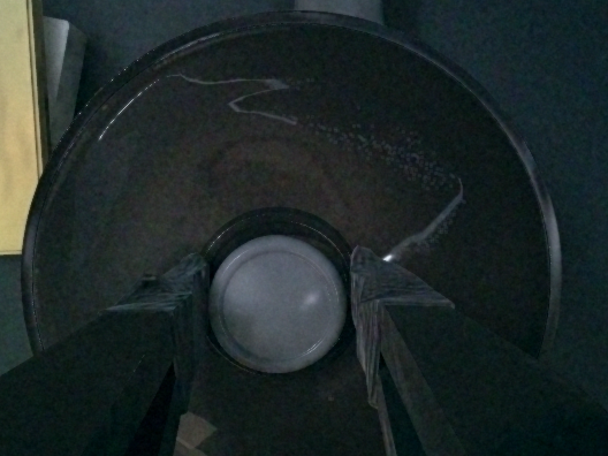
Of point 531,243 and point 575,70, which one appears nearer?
point 531,243

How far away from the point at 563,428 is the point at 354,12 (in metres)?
0.155

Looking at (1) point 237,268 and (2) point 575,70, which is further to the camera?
(2) point 575,70

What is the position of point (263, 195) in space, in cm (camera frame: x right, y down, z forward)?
(-0.9, -0.7, 15.7)

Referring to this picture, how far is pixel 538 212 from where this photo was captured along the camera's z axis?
0.538 feet

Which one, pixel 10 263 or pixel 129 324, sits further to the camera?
pixel 10 263

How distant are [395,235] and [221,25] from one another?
0.059 meters

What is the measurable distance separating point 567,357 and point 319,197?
140mm

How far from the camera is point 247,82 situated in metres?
0.156

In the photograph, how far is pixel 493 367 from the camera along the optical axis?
100mm

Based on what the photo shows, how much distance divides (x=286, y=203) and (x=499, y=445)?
3.30 inches

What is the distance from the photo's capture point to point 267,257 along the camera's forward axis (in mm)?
144

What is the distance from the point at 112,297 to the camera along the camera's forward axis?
158 millimetres

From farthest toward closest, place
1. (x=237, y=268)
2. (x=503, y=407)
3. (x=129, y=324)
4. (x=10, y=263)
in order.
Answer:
(x=10, y=263)
(x=237, y=268)
(x=129, y=324)
(x=503, y=407)

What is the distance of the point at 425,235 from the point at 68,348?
0.080 meters

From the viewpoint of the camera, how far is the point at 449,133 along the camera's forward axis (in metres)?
0.158

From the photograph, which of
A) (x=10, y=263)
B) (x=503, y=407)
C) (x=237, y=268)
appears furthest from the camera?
(x=10, y=263)

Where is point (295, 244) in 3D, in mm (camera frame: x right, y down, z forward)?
(-2, 3, 144)

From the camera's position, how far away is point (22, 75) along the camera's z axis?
0.690 feet

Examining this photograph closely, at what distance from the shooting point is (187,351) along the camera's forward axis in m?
0.131

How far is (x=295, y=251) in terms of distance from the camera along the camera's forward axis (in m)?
0.144

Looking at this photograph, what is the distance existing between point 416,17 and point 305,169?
11.3 cm

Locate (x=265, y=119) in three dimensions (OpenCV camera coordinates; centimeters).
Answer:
(-0.8, -2.3, 15.6)
